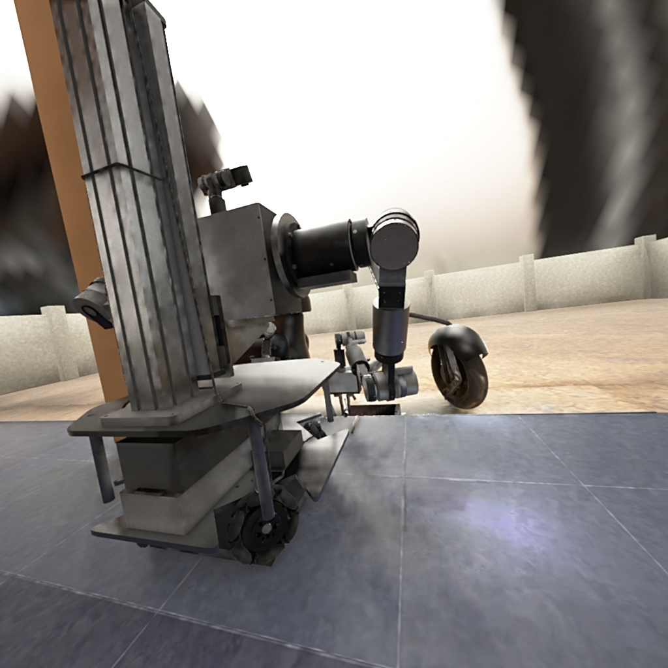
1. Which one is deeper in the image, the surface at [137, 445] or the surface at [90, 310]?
The surface at [90, 310].
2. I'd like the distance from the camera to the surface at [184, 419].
Approximately 44.0 centimetres.
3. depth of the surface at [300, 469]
I'd say 58.5 centimetres.
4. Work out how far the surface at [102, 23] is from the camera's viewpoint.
The camera is 43.3 centimetres from the surface at [102, 23].
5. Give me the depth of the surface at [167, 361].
Somewhere near 47.6 centimetres.
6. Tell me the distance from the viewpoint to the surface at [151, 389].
Roughly 46.3 centimetres from the viewpoint.
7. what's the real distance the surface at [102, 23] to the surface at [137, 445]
69.8 centimetres
